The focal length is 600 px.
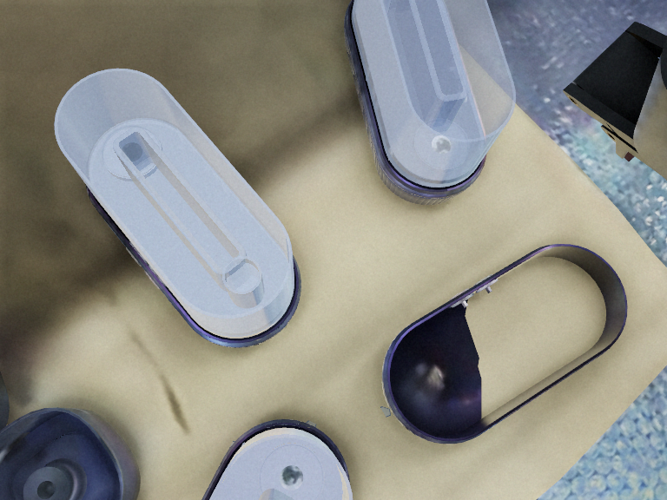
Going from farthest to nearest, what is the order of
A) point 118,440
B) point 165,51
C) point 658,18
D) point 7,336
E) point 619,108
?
1. point 658,18
2. point 165,51
3. point 7,336
4. point 118,440
5. point 619,108

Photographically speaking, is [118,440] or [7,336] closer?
[118,440]

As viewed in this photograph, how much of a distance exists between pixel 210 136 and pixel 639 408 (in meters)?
0.353

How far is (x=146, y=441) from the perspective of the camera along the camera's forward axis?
1.222 ft

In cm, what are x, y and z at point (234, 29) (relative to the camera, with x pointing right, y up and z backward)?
(-7.5, 16.8, -45.5)

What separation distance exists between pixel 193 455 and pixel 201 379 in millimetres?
46

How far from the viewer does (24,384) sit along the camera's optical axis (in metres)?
0.376

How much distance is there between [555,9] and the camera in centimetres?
48.8

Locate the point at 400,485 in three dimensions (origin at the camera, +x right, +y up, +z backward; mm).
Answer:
(42, -149, -376)

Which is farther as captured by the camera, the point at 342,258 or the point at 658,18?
the point at 658,18

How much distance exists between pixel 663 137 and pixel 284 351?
11.81 inches

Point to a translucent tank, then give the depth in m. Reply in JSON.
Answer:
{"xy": [444, 126], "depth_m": 0.390}

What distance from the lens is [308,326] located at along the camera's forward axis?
1.308 ft

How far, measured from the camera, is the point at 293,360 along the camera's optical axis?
392 mm

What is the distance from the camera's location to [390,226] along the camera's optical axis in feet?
1.380

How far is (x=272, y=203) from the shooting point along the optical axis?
1.377 feet

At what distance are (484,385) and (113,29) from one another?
1.218 feet

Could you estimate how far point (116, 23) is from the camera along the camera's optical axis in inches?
17.66
